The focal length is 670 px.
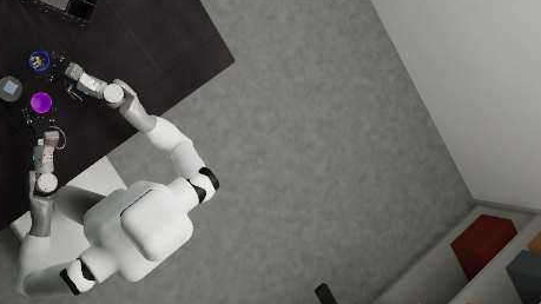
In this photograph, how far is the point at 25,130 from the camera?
2.231 meters

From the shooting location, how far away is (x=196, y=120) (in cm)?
336.7

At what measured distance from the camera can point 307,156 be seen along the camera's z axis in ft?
12.181

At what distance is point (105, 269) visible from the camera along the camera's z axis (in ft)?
6.186

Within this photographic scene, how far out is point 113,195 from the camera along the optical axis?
2.184 metres

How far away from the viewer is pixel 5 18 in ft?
7.121

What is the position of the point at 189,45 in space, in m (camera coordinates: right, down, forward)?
(-0.311, -0.405, 2.512)

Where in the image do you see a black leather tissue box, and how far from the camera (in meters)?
(83,6), 2.277 meters

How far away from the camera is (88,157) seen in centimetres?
234.9

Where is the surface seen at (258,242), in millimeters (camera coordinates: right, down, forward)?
(-70, 468, 3594)

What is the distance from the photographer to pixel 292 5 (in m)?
3.608
